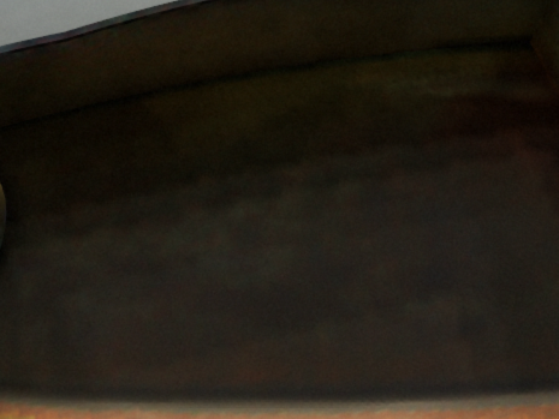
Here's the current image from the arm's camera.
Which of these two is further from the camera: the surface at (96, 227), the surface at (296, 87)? the surface at (296, 87)
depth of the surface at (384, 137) 0.284 m
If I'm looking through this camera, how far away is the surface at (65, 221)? 0.252 m
